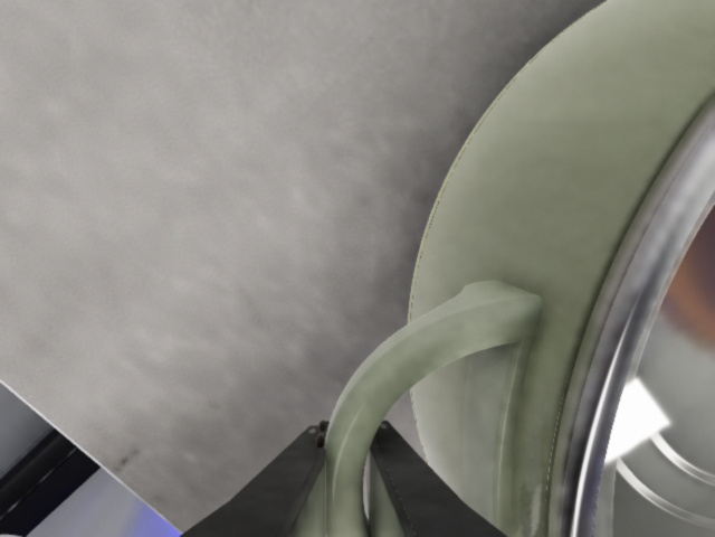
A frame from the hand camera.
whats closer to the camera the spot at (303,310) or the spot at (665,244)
the spot at (665,244)

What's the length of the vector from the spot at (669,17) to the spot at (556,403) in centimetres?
about 8.1cm

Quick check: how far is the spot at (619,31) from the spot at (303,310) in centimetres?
about 17.3cm

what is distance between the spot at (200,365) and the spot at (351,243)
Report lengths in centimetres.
about 8.5cm

